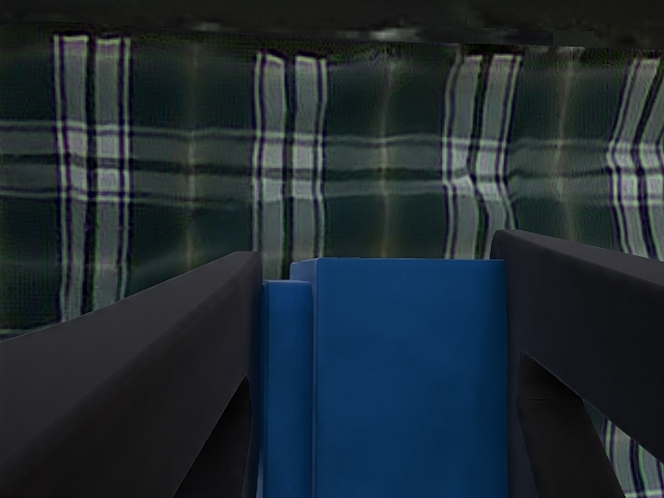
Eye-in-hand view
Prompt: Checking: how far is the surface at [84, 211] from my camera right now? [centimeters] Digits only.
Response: 13.3

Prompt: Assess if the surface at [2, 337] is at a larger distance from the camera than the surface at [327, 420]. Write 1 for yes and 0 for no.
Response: 1

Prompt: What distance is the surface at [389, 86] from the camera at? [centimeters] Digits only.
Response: 13.8

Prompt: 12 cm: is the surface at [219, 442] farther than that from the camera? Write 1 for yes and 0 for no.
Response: 0

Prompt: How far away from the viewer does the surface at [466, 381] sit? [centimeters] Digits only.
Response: 6.5

